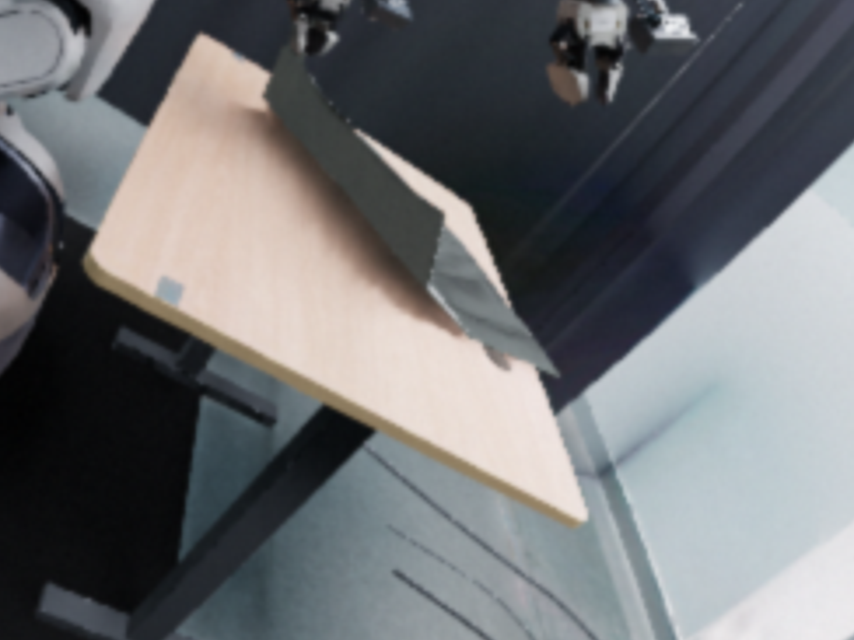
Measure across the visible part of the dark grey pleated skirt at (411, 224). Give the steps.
Actual size ≈ 53.6 cm
Edges: (276, 65), (533, 367)
Size in pixels = sqrt((533 - 276)^2 + (367 - 65)^2) = 397 px
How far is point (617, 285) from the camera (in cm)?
209.6
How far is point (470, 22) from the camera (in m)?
1.959
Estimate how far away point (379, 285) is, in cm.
91.2
